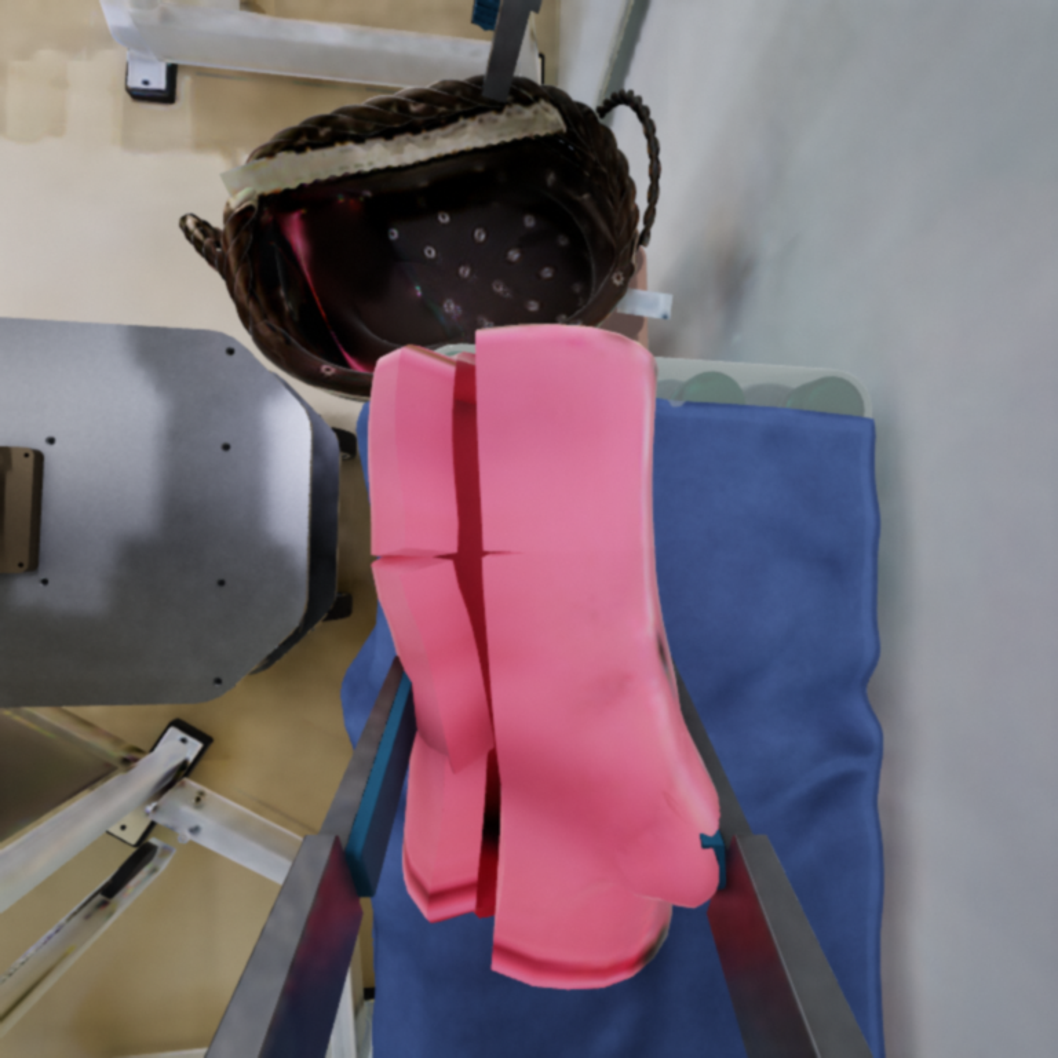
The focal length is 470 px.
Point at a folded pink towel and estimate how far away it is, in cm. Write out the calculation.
Pixel: (553, 521)
Opposite edges: (507, 326), (576, 988)
Span in the image = √((576 - 507)² + (988 - 326)²) = 666 px
True span ≈ 14.0 cm
Distance from the camera = focal length × true span / span in the image = 470 × 14.0 / 666 = 9.9 cm
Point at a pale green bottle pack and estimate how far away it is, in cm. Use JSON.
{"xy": [852, 393], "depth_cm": 23.1}
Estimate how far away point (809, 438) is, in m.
0.223
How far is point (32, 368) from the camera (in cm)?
64.6
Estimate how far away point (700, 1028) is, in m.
0.204
